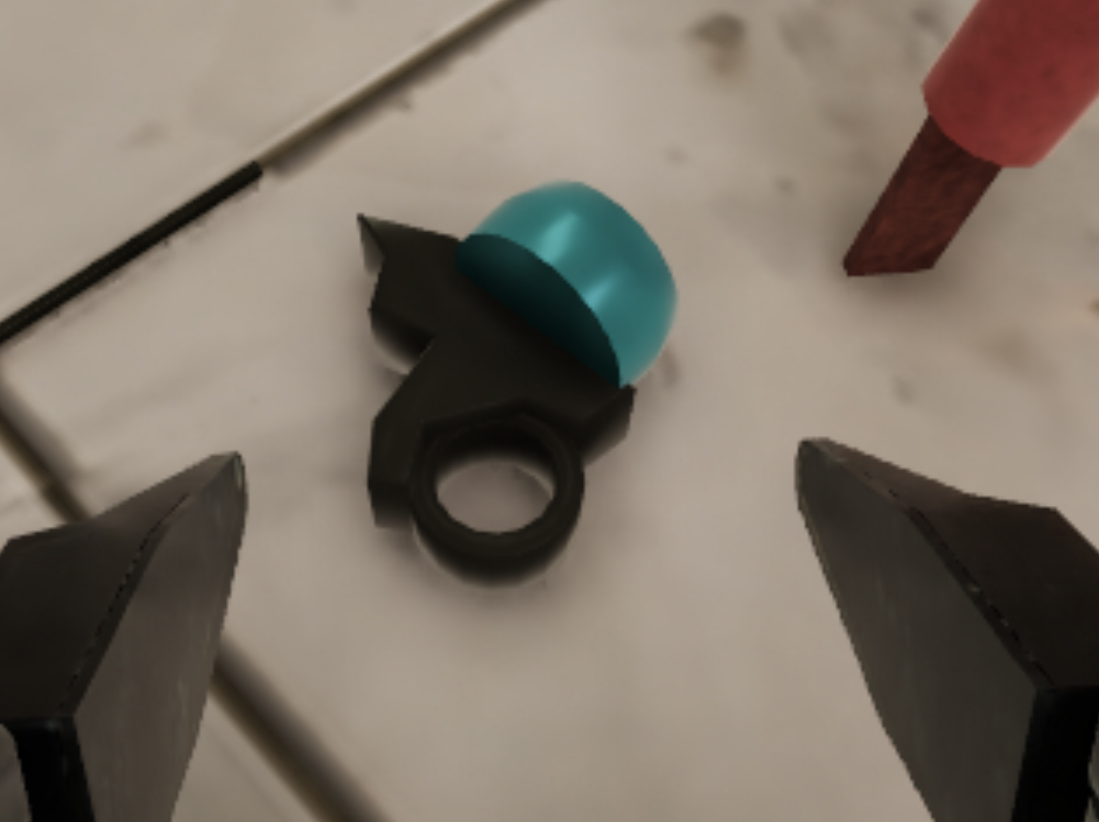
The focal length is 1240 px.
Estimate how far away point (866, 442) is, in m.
0.190
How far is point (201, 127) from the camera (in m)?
0.218
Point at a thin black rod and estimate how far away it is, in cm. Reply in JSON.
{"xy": [92, 271], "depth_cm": 20.0}
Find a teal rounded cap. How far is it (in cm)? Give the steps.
Position in the image: (537, 327)
Endpoints: (515, 196), (530, 583)
Span in pixels = sqrt((530 - 515)^2 + (583 - 196)^2) = 387 px
Physical span ≈ 5.4 cm
Distance from the camera = focal length * physical span / span in pixels = 1240 * 5.4 / 387 = 17.3 cm
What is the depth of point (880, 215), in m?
0.190
